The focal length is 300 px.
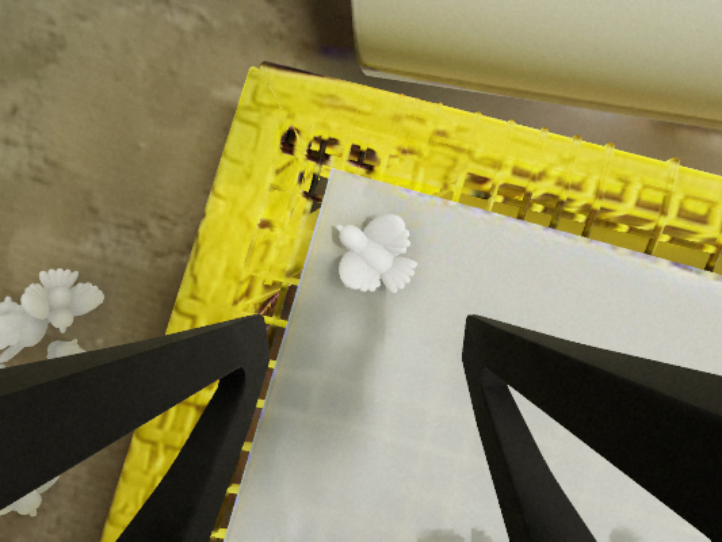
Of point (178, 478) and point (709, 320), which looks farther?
point (709, 320)

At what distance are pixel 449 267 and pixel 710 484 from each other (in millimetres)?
98

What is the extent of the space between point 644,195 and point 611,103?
0.162ft

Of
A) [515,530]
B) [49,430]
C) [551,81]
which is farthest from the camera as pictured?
[551,81]

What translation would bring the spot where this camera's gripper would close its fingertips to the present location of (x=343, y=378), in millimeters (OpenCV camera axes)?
(-8, 24, 37)

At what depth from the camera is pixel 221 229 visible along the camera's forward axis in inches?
4.72

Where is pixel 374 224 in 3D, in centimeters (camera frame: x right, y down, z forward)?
(0.6, -1.7, 11.1)

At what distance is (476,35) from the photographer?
107 mm

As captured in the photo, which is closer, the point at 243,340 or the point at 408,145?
the point at 243,340

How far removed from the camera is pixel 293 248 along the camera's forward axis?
12.1 cm

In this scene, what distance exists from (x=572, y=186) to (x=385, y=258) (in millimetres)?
77

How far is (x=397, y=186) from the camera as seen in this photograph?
0.116m

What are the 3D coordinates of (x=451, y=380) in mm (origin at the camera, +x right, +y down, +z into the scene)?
(36, 43, 117)

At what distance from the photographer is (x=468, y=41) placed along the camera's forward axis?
0.360 ft

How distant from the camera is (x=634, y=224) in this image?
0.389ft

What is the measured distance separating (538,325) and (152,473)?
154mm

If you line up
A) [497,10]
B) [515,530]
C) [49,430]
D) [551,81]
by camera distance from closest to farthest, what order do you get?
[49,430]
[515,530]
[497,10]
[551,81]

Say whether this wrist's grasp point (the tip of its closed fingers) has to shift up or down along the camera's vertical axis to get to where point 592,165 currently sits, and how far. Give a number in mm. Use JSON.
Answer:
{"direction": "up", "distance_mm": 58}

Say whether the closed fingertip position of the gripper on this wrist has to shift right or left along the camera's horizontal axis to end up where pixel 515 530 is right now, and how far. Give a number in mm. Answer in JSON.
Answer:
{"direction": "right", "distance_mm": 26}

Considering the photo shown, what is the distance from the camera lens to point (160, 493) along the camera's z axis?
0.055 m

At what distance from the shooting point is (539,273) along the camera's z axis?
0.113 m

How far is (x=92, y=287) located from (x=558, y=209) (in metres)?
0.236

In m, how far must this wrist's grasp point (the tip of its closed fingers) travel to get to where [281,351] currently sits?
0.049

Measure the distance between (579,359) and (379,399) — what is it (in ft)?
0.307

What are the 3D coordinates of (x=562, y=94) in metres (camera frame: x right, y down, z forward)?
(0.089, -0.077, 0.127)

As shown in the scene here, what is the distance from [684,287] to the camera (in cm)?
10.6
